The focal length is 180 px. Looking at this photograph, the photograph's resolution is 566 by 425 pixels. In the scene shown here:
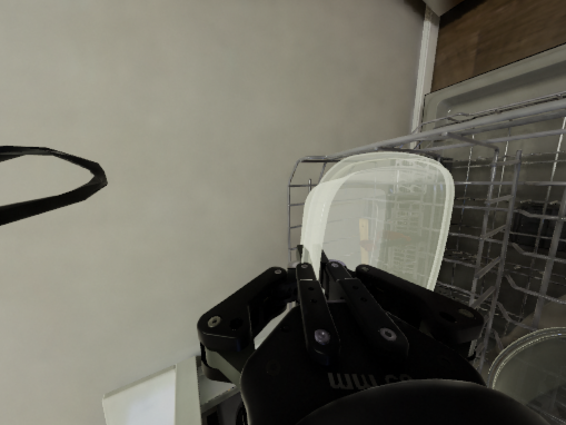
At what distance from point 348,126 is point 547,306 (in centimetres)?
49.1

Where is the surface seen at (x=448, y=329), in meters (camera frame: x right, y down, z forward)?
(0.069, 0.049, 0.075)

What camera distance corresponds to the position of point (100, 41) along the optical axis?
0.851 ft

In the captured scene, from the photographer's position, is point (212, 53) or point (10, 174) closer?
point (10, 174)

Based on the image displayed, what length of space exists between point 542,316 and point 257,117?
526 mm

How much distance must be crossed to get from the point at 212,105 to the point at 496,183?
0.45 metres

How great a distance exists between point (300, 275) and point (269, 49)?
469 mm

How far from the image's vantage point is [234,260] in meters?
0.41

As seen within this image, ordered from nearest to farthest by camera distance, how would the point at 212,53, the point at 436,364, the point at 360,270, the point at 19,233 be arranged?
the point at 436,364, the point at 360,270, the point at 19,233, the point at 212,53

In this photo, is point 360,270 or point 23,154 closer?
point 23,154

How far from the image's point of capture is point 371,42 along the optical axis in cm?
51.7

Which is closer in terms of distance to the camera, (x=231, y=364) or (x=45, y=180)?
(x=231, y=364)

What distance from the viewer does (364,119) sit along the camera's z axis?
54.7 cm

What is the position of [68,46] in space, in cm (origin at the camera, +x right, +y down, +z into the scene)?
(-29.4, -22.7, 24.6)

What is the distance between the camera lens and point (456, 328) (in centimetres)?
7.4

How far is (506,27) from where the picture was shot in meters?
0.53

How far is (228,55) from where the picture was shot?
0.34m

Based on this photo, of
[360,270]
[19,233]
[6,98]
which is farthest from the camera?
[19,233]

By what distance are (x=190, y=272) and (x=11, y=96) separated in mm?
340

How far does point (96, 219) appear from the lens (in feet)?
0.93

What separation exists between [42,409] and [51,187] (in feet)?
1.17

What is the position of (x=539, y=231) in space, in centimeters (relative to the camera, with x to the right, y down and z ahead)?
(53.5, 4.1, 37.1)

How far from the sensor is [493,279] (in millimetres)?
488
